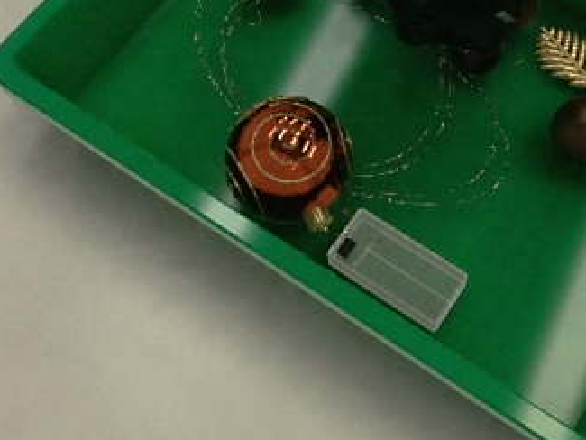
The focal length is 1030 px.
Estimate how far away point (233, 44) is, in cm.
59.2
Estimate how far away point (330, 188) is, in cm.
50.9
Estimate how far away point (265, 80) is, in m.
0.583
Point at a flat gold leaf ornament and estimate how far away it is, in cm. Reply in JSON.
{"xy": [552, 42], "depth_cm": 59.5}
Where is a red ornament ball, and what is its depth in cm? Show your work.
Position in the image: (300, 172)
Opposite edges: (223, 144), (351, 173)
Span in the image = sqrt((351 - 223)**2 + (173 - 144)**2) = 131 px
True span ~ 6.5 cm
Distance from the camera = focal length * true span / span in the image = 1030 * 6.5 / 131 = 51.1 cm
